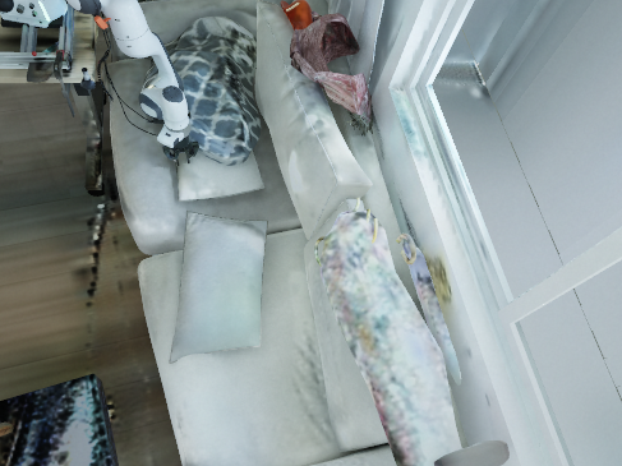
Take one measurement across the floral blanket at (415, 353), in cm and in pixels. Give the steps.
Real size ≈ 28.8 cm
Edge pixels: (360, 372), (451, 342)
Apparent size = √((451 − 360)² + (372 − 342)²) = 96 px
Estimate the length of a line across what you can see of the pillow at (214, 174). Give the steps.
Real size ≈ 33.1 cm
Edge pixels: (177, 178), (260, 171)
Apparent size = √((260 − 177)² + (178 − 171)²) = 83 px
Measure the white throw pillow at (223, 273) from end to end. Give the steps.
Real size ≈ 53.0 cm
Edge pixels: (214, 352), (230, 218)
Apparent size = √((230 − 214)² + (352 − 218)²) = 135 px
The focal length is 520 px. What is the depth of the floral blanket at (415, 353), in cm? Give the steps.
Depth = focal length × real size / apparent size = 520 × 28.8 / 96 = 156.0 cm
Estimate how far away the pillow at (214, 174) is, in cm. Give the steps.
Depth = focal length × real size / apparent size = 520 × 33.1 / 83 = 207.4 cm
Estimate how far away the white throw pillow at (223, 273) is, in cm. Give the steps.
Depth = focal length × real size / apparent size = 520 × 53.0 / 135 = 204.1 cm
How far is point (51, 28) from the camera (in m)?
1.849
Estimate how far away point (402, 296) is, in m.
1.582
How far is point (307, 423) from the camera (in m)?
1.855
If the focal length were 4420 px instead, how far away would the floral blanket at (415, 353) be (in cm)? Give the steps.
Depth = focal length × real size / apparent size = 4420 × 28.8 / 96 = 1326.0 cm
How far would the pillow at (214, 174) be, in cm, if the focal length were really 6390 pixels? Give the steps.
Depth = focal length × real size / apparent size = 6390 × 33.1 / 83 = 2548.3 cm
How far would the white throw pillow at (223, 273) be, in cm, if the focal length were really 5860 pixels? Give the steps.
Depth = focal length × real size / apparent size = 5860 × 53.0 / 135 = 2300.6 cm
